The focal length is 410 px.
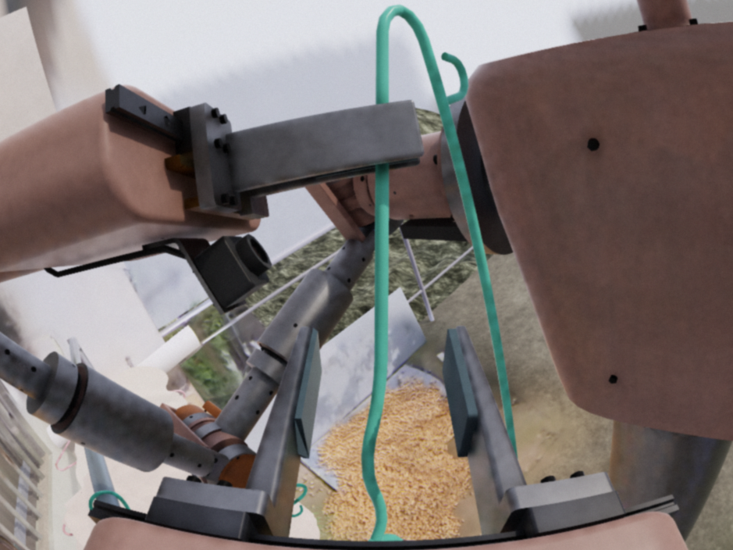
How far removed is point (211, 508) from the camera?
0.242ft

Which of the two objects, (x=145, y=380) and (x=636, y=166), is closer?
(x=636, y=166)

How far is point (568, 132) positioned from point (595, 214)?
5.3 centimetres

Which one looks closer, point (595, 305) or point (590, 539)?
point (590, 539)

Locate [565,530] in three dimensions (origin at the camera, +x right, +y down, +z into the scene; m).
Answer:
(0.042, 0.055, 0.068)

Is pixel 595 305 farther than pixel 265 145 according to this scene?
Yes

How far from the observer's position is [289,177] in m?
0.146

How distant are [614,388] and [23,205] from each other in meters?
0.372

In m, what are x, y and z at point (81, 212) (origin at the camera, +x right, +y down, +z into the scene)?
(-0.082, -0.017, 0.096)

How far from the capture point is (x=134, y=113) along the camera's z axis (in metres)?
0.095

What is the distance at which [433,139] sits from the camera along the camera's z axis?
1.263 ft

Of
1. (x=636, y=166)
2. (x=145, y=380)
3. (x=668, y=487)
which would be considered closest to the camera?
(x=636, y=166)

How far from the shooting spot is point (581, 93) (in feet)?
0.616

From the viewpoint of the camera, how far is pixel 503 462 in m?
0.092

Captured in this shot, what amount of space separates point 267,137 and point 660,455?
428mm

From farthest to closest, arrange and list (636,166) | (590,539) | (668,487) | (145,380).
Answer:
(145,380) → (668,487) → (636,166) → (590,539)

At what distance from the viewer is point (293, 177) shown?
146mm

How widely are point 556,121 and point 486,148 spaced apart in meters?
0.064

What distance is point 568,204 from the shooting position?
0.231m

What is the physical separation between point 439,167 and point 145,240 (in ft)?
0.874

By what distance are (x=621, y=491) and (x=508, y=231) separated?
365 millimetres

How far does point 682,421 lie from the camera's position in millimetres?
239

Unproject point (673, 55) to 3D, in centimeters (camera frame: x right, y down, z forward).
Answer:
(15.4, -10.9, 14.1)
